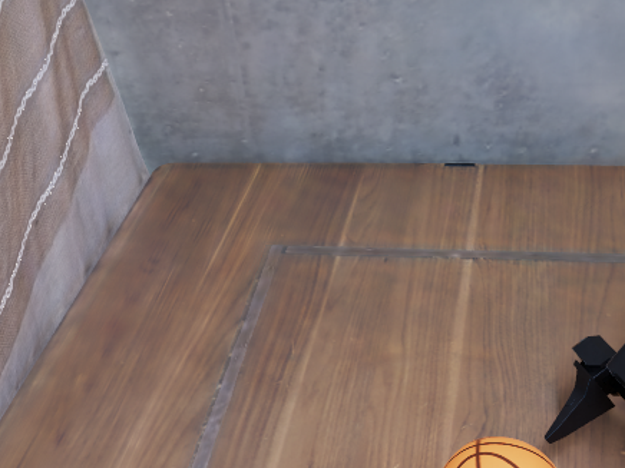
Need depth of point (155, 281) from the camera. ~1196 mm
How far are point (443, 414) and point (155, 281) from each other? ~458 mm
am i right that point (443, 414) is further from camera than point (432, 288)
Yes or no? No
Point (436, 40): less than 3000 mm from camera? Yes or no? Yes
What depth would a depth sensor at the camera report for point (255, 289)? ~1155 mm
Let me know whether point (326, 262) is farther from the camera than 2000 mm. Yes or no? No
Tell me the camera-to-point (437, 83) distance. ~1280 mm
